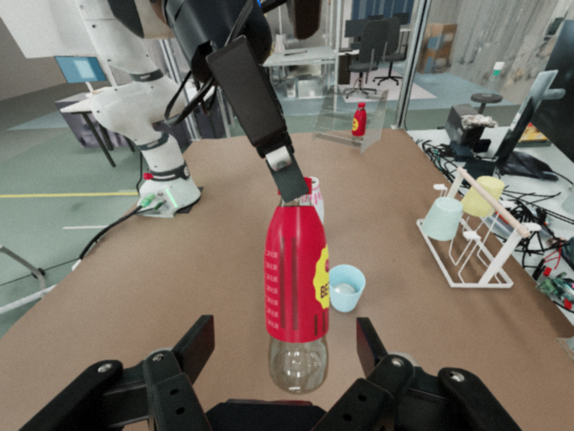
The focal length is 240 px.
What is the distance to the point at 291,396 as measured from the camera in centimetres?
42.2

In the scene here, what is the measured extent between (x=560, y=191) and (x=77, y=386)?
125.1 cm

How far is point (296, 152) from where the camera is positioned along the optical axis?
1.19 m

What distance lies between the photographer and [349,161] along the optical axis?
1.08 metres

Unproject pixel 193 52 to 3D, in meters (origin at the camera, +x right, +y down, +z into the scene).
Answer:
(-0.071, -0.123, 0.182)

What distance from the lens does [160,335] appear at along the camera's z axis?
522 mm

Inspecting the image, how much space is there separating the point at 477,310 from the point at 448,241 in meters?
0.21

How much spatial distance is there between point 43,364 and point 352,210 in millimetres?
843

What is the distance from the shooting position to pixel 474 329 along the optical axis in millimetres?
488

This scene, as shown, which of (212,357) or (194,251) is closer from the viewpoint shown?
(212,357)

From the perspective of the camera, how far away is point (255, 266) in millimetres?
651

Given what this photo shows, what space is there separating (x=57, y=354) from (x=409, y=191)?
1055mm

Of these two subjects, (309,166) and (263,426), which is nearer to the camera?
(263,426)

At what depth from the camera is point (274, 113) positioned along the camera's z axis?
15.8cm

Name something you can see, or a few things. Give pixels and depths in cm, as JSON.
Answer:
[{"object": "light blue cup", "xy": [344, 297], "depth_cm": 48.2}, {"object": "black box", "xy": [460, 123], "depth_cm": 108.8}, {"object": "light green cup", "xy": [442, 223], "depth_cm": 55.9}, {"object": "white cup rack", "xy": [462, 173], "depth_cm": 61.0}, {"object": "clear acrylic stand", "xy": [325, 117], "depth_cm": 127.8}]

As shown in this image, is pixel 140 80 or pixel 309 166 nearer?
pixel 140 80

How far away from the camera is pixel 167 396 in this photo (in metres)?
0.08

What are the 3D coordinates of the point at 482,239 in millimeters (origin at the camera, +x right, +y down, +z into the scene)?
(544, 65, 673)
